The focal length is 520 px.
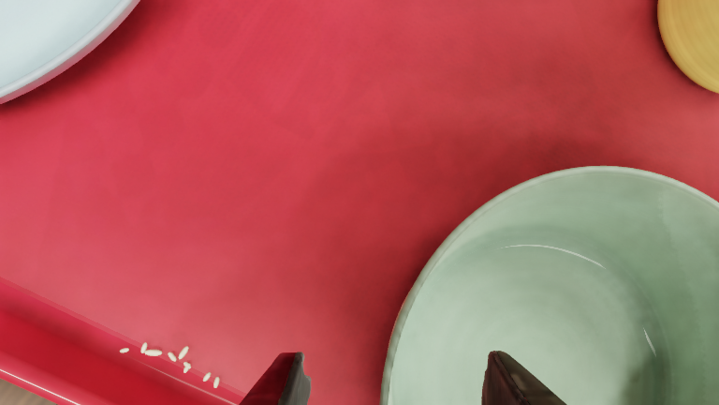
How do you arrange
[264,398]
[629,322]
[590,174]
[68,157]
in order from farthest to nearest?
[629,322]
[68,157]
[590,174]
[264,398]

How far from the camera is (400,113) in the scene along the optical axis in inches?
6.90

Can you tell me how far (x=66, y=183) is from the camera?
15.5 centimetres

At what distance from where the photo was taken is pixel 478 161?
178 mm

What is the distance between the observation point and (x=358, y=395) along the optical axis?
0.16 meters

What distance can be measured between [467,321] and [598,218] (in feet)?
0.17

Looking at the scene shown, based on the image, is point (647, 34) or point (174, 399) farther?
point (647, 34)

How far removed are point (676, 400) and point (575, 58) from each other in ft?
0.40

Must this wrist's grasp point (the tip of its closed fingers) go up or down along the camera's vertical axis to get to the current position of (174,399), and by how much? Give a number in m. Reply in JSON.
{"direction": "down", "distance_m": 0.021}

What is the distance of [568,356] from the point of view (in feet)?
0.56

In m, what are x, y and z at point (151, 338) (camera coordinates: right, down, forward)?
(-0.062, 0.040, 0.154)

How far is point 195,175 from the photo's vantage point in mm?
162

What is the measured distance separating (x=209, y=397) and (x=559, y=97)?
15.3cm

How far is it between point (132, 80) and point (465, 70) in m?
0.11

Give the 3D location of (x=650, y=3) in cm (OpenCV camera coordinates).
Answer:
(11.0, -7.5, 19.7)

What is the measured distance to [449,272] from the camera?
0.17 m

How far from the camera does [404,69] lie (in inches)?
6.98

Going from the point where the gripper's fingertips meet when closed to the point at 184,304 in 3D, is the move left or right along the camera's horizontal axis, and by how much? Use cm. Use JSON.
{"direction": "left", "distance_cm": 6.0}

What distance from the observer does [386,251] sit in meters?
0.17

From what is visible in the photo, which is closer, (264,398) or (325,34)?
(264,398)

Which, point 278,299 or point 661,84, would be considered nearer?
point 278,299

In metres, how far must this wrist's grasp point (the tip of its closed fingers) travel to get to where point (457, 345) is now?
0.07

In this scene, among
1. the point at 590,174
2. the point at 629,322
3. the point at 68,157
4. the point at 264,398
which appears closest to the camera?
the point at 264,398

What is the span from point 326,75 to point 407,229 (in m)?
0.06

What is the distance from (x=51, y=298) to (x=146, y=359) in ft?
0.11

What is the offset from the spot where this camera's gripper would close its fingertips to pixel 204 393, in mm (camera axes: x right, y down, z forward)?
(-53, 22, 53)

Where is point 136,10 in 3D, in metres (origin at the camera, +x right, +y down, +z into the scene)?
(-0.070, -0.060, 0.164)
